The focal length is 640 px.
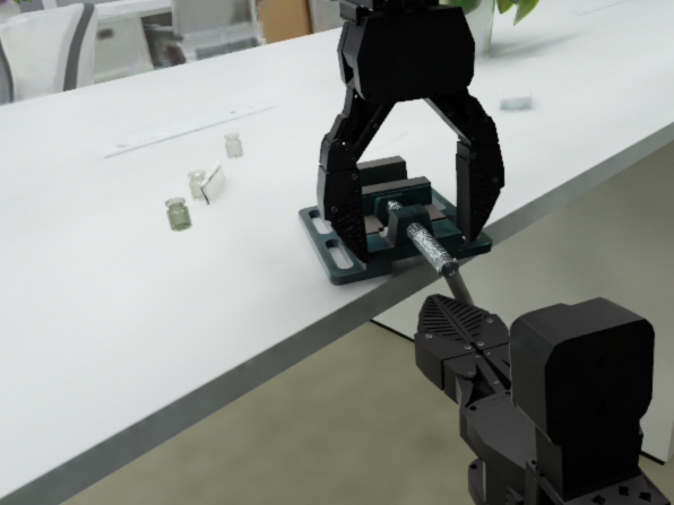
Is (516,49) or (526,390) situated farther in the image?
(516,49)

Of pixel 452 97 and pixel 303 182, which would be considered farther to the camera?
pixel 303 182

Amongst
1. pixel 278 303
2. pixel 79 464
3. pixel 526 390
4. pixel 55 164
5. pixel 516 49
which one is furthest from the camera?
pixel 516 49

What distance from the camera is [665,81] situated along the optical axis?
93.5cm

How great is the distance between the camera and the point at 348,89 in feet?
1.455

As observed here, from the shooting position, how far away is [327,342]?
47.1 cm

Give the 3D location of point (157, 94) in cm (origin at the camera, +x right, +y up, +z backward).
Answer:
(-35.3, 31.2, -128.6)

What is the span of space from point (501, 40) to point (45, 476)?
4.294 ft

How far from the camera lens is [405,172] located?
615mm

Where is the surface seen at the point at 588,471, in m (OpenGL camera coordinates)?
(0.103, -0.090, -0.255)

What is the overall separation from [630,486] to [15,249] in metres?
0.598

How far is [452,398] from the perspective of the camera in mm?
390

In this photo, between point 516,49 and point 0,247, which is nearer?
point 0,247

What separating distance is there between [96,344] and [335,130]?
0.757ft

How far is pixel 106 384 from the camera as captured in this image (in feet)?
1.372

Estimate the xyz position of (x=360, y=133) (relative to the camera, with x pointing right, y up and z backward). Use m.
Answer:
(0.017, 0.083, -0.449)

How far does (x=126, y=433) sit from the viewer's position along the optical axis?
1.239 feet

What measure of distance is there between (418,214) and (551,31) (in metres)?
1.130

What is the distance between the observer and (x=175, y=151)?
2.946 feet

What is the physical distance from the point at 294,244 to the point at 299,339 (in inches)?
5.73

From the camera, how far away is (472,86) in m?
1.046

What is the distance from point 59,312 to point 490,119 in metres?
0.367

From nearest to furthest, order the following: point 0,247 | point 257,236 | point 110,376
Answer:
point 110,376 → point 257,236 → point 0,247
